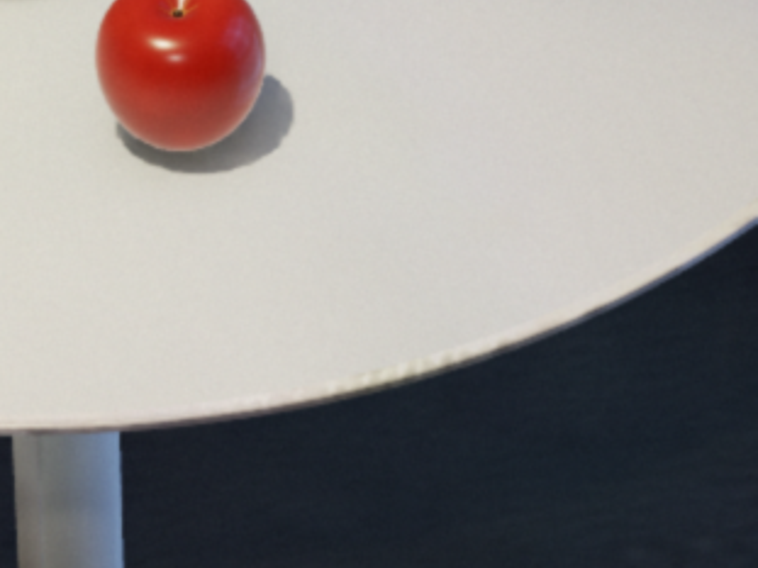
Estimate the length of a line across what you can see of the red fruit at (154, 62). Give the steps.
True size ≈ 7.5 cm
Opposite edges: (95, 62), (265, 62)
Size in pixels = 265 - 95 = 170 px
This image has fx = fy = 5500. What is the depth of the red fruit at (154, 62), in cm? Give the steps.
Distance from the camera = focal length × true size / size in pixels = 5500 × 7.5 / 170 = 242.6 cm
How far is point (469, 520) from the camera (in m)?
3.767
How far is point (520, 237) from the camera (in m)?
2.407
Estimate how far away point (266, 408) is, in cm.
234.1
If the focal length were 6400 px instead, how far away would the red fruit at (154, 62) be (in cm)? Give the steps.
Distance from the camera = focal length × true size / size in pixels = 6400 × 7.5 / 170 = 282.4 cm
